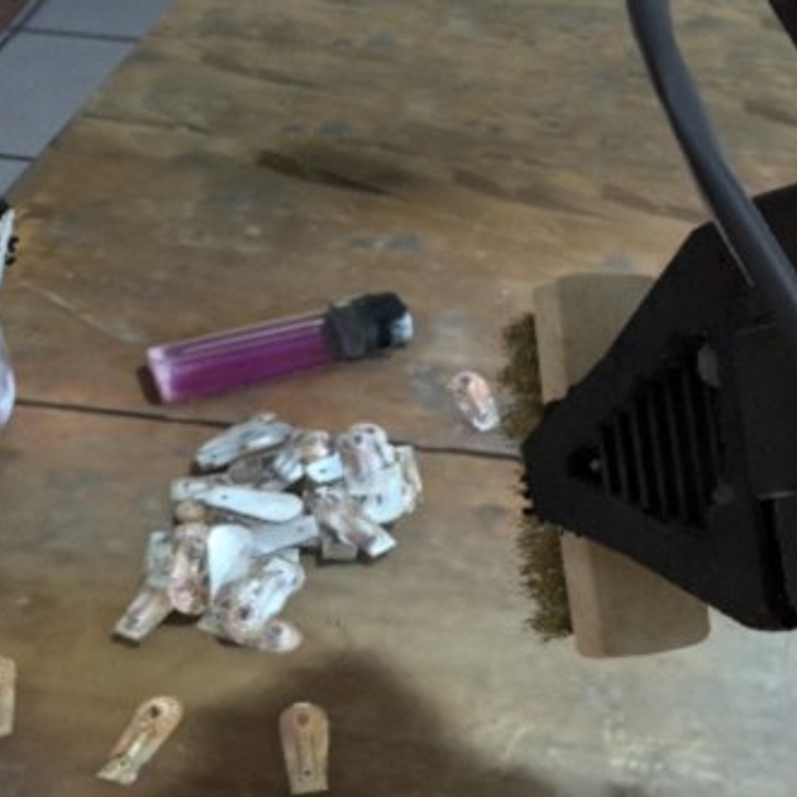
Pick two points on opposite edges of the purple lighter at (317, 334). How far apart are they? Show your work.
Real span ~ 7.9 cm
Edge pixels: (154, 377), (409, 311)
Span in pixels = sqrt((409 - 154)**2 + (377 - 311)**2) = 263 px
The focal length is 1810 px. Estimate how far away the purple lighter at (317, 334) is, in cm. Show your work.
Distance = focal length * real span / span in pixels = 1810 * 7.9 / 263 = 54.4 cm
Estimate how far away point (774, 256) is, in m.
0.22
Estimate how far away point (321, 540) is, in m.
0.49
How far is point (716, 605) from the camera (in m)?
0.30
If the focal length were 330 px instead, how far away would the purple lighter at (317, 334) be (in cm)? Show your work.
Distance = focal length * real span / span in pixels = 330 * 7.9 / 263 = 9.9 cm
